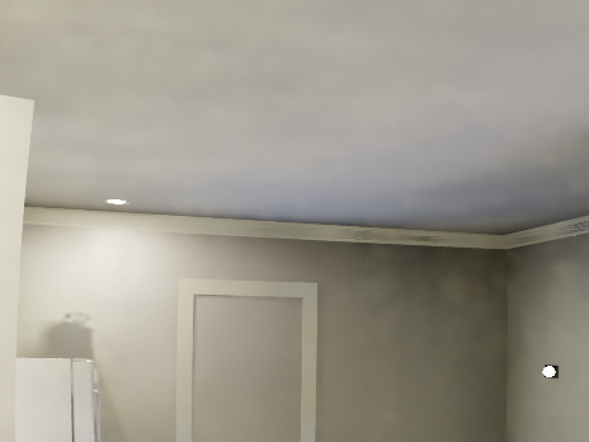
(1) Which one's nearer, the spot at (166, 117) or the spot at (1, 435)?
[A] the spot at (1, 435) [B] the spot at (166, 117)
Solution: A
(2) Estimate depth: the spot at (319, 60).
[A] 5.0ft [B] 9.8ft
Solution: A
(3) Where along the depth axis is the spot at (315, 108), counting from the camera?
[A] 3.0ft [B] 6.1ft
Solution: B
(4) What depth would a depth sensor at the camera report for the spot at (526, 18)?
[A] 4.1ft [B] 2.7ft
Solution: A
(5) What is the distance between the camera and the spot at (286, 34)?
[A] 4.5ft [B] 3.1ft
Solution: A
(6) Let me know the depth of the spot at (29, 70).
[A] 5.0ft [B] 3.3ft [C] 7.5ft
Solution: A
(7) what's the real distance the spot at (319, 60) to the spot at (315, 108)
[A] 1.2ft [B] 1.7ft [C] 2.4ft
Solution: A
